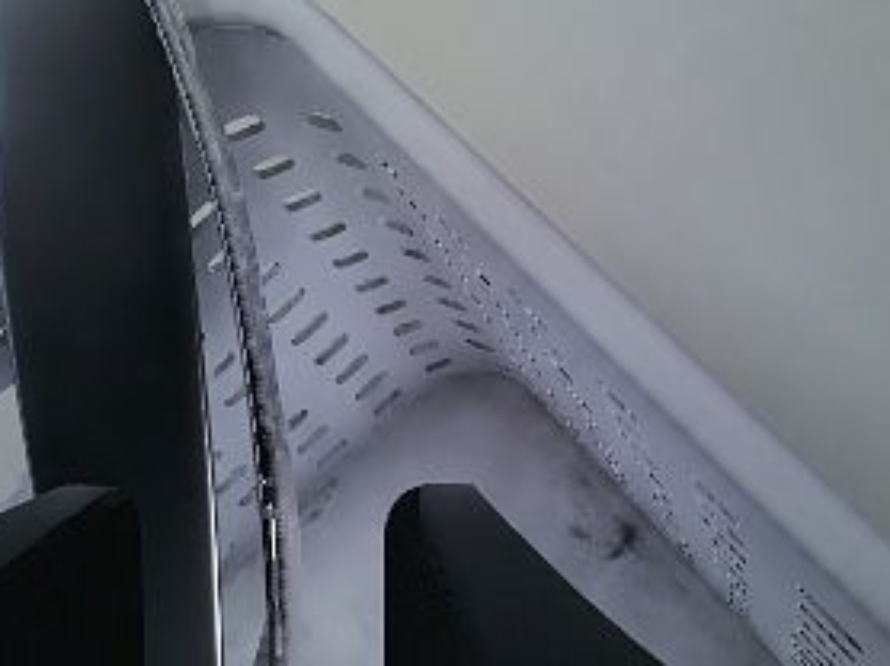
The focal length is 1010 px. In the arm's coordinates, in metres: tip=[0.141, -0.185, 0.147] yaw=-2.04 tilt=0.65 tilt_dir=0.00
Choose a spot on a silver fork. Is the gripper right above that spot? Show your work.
Silver fork: at (286, 558)
Going straight down, the gripper lands at: (529, 651)
Gap right in the image ≈ -0.001 m
Gap up in the image ≈ 0.005 m
Image right, in the arm's axes = (cos(yaw), sin(yaw)) = (cos(-2.04), sin(-2.04)) = (-0.452, -0.892)
Image up, in the arm's axes = (-sin(yaw), cos(yaw)) = (0.892, -0.452)
Move = gap right * image right + gap up * image up = -0.001 * (-0.452, -0.892) + 0.005 * (0.892, -0.452) = (0.005, -0.001) m
Target = tip + move = (0.141, -0.185) + (0.005, -0.001) = (0.146, -0.186) m
Length of the move = sqrt(0.005^2 + (-0.001)^2) = 0.005 m
Lined up (within 0.02 m)? 0.005 < 0.02, so yes
